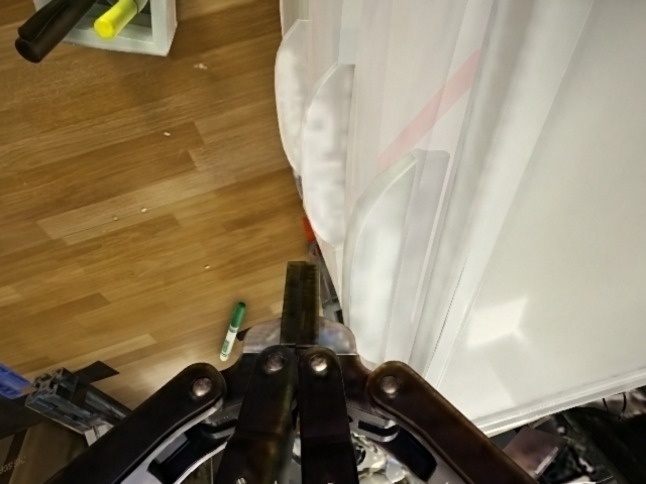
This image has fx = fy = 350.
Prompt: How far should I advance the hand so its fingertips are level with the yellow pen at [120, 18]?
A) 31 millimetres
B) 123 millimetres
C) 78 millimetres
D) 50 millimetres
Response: B) 123 millimetres

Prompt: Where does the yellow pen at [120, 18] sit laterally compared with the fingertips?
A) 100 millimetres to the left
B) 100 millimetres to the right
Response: A) 100 millimetres to the left

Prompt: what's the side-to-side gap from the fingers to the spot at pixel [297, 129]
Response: 11 millimetres to the left

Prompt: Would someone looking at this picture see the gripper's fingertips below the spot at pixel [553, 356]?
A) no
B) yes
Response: A) no

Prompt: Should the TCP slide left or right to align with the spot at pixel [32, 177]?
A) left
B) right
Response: A) left

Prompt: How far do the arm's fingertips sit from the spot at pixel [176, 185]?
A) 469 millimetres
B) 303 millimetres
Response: B) 303 millimetres

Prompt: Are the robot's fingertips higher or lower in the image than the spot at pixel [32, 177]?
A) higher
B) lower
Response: B) lower

